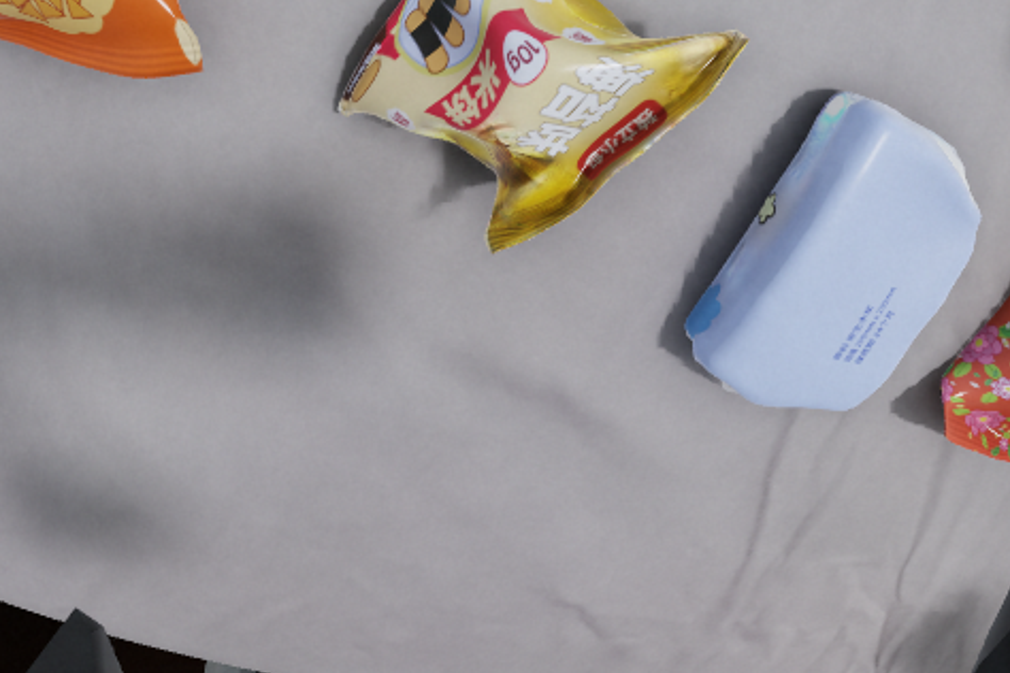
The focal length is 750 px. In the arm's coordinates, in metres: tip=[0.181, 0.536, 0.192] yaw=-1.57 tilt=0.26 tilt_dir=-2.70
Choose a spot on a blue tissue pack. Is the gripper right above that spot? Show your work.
Blue tissue pack: at (817, 335)
Where the gripper would land: (482, 201)
Gap right in the picture ≈ 0.103 m
Gap up in the picture ≈ -0.036 m
Picture right, in the arm's axes = (cos(yaw), sin(yaw)) = (cos(-1.57), sin(-1.57)) = (0.001, -1.000)
Picture up, in the arm's axes = (-sin(yaw), cos(yaw)) = (1.000, 0.001)
Move = gap right * picture right + gap up * picture up = 0.103 * (0.001, -1.000) + (-0.036) * (1.000, 0.001) = (-0.036, -0.103) m
New position = tip + move = (0.181, 0.536) + (-0.036, -0.103) = (0.145, 0.433) m
Length of the move = sqrt((-0.036)^2 + (-0.103)^2) = 0.109 m
Lined up (within 0.02 m)? 0.109 >= 0.02, so no
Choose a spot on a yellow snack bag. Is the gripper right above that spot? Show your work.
Yellow snack bag: at (465, 54)
Where the gripper would land: (482, 201)
Gap right in the picture ≈ -0.004 m
Gap up in the picture ≈ 0.051 m
Picture right, in the arm's axes = (cos(yaw), sin(yaw)) = (cos(-1.57), sin(-1.57)) = (0.001, -1.000)
Picture up, in the arm's axes = (-sin(yaw), cos(yaw)) = (1.000, 0.001)
Move = gap right * picture right + gap up * picture up = -0.004 * (0.001, -1.000) + 0.051 * (1.000, 0.001) = (0.051, 0.004) m
New position = tip + move = (0.181, 0.536) + (0.051, 0.004) = (0.232, 0.540) m
Length of the move = sqrt(0.051^2 + 0.004^2) = 0.051 m
Lined up (within 0.02 m)? 0.051 >= 0.02, so no
